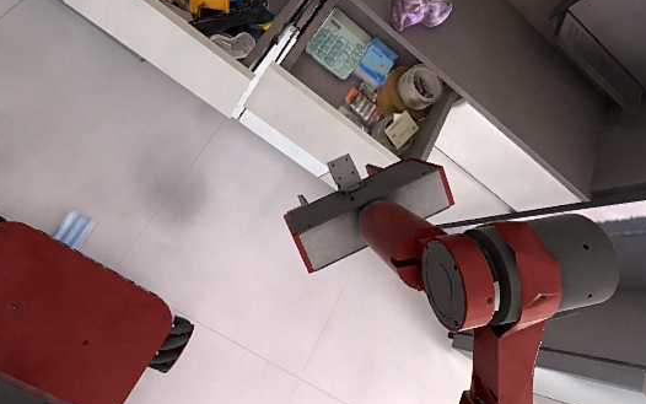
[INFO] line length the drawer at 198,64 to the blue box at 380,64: 419 millimeters
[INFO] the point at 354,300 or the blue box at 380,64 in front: the blue box at 380,64
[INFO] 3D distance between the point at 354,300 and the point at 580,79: 1187 millimeters
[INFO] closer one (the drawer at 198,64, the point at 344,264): the drawer at 198,64
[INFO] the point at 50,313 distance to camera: 1076 millimeters
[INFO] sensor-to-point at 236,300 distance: 1595 millimeters
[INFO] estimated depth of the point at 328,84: 930 millimeters
